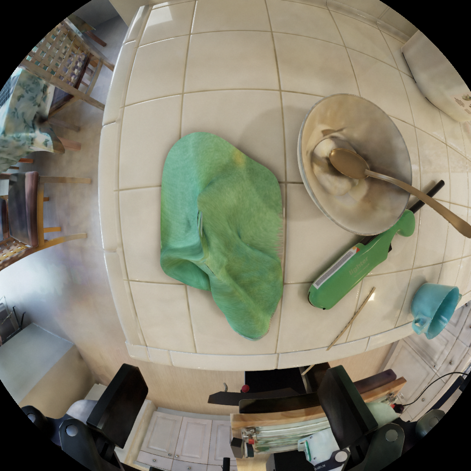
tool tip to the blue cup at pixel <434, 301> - 31.3 cm
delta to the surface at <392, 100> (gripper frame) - 22.9 cm to the right; 24.4 cm up; 12.1 cm forward
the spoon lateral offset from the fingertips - 10.8 cm to the right
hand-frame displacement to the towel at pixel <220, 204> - 1.2 cm to the left; 7.7 cm up; 10.4 cm forward
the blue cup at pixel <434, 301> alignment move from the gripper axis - 30.0 cm to the right; 4.7 cm down
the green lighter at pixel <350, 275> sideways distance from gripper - 13.0 cm to the right
